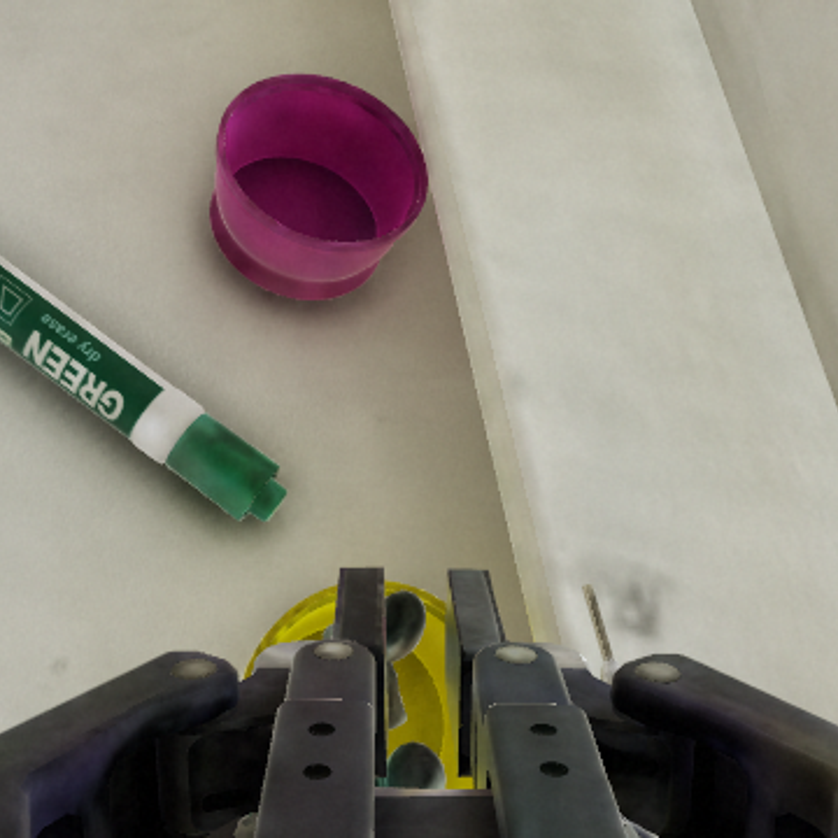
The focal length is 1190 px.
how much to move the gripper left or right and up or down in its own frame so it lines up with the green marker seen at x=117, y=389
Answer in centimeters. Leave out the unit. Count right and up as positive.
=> -7.3, 2.0
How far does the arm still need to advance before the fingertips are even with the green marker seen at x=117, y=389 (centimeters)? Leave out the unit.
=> 9.2
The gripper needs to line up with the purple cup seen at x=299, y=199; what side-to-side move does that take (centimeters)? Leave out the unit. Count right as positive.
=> -3.3
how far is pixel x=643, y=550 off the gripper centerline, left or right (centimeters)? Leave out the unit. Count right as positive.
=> 4.8
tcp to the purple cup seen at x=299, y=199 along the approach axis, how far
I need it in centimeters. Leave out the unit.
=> 16.7
